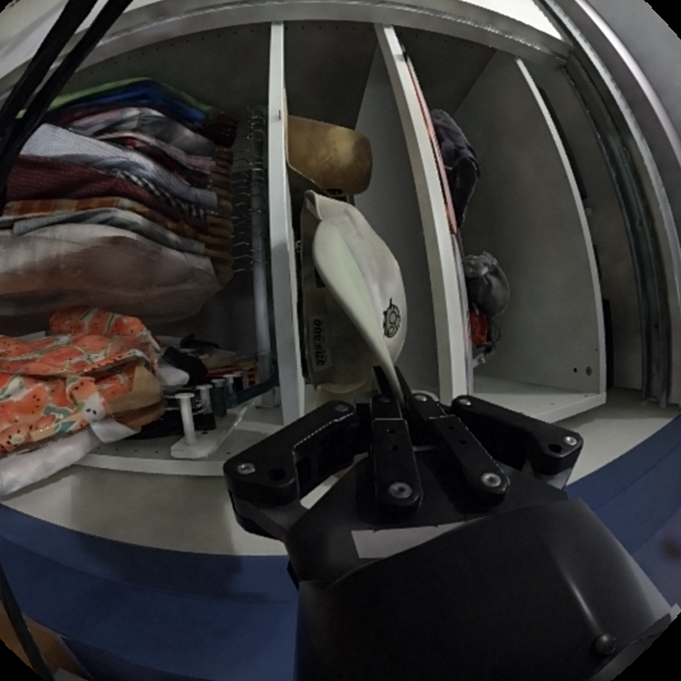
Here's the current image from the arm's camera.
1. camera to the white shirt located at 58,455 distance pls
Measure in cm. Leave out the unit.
24.0
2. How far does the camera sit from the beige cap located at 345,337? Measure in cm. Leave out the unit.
35.3
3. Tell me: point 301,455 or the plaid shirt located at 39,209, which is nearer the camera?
point 301,455
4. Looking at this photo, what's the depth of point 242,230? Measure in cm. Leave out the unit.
89.3
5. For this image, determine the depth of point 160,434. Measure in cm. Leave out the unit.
35.4
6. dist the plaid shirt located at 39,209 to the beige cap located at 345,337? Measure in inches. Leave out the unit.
20.7
